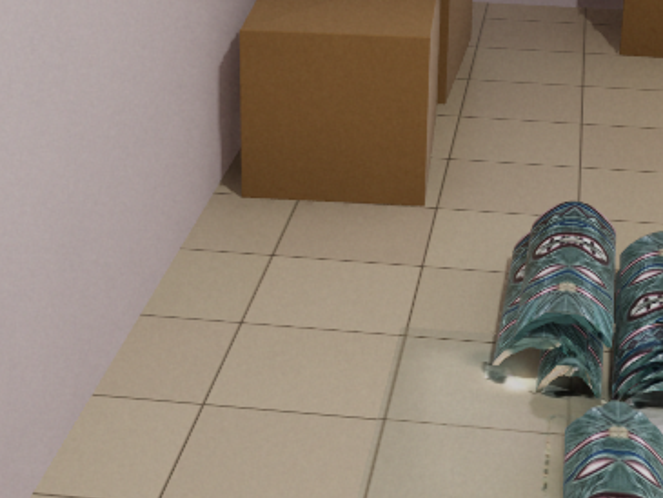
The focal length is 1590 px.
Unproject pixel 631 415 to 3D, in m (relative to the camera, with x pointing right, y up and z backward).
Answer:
(0.471, -0.261, -2.503)

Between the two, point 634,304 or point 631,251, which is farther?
point 631,251

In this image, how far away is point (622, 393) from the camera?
2.632 m

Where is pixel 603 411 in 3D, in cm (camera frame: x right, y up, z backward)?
(43.0, -25.6, -251.2)

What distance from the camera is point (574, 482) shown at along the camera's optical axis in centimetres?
238.6

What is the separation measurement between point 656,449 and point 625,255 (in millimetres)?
647

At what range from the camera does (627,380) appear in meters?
2.622

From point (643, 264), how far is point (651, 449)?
0.567 m

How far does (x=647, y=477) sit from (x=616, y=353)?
432 mm

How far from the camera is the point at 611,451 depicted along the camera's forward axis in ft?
7.857

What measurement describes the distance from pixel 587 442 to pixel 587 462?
0.060 metres

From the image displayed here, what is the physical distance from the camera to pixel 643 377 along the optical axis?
102.94 inches

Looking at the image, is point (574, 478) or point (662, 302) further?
point (662, 302)

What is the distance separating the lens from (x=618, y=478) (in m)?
2.322

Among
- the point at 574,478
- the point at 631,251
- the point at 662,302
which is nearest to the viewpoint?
the point at 574,478

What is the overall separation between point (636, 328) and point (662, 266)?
0.726ft

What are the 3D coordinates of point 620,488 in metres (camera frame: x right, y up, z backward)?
(0.417, -0.344, -2.301)

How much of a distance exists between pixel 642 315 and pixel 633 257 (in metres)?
0.271

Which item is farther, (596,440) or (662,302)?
(662,302)

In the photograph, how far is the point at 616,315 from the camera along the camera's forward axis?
2.909 meters

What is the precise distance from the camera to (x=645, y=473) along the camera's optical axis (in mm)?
2369

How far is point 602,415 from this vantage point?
2505mm

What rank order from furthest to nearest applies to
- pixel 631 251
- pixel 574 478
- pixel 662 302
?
1. pixel 631 251
2. pixel 662 302
3. pixel 574 478
